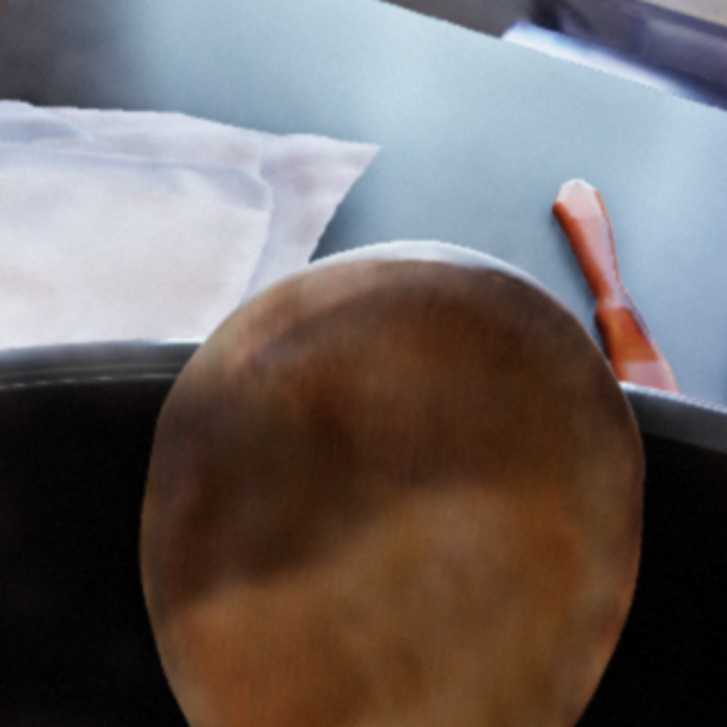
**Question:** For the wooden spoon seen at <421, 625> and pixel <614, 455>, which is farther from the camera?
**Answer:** Probably the wooden spoon seen at <421, 625>.

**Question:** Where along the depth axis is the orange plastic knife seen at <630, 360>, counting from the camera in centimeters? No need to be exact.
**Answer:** Its depth is about 47 cm.

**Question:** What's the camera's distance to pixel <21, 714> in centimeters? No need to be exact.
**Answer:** The camera is 14 cm from pixel <21, 714>.

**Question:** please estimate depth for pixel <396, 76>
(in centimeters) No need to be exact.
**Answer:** Looks like 59 cm.

